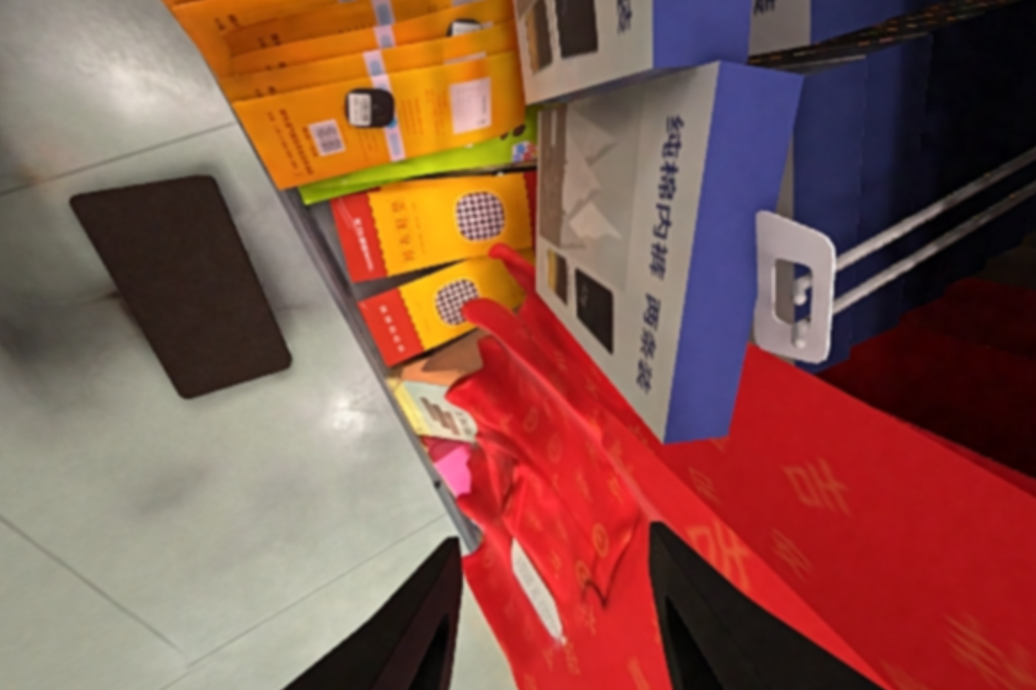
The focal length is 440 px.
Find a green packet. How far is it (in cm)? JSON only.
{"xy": [524, 146], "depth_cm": 57.1}
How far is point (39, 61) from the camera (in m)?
0.493
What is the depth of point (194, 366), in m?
0.635
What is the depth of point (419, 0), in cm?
40.3
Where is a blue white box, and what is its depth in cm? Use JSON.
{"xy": [623, 229], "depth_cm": 19.0}
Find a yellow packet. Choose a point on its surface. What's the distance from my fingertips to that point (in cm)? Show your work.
Where the fingertips would meet: at (554, 551), depth ≈ 10.5 cm
Yellow packet: at (453, 233), depth ≈ 58.0 cm
Ahead = object depth - fingertip depth = 58.0 - 10.5 = 47.5 cm
Right of the fingertips ≈ -12.7 cm
Down from the fingertips ≈ -15.0 cm
Distance = sqrt(ahead^2 + right^2 + down^2) = sqrt(47.5^2 + (-12.7)^2 + (-15.0)^2) = 51.4 cm
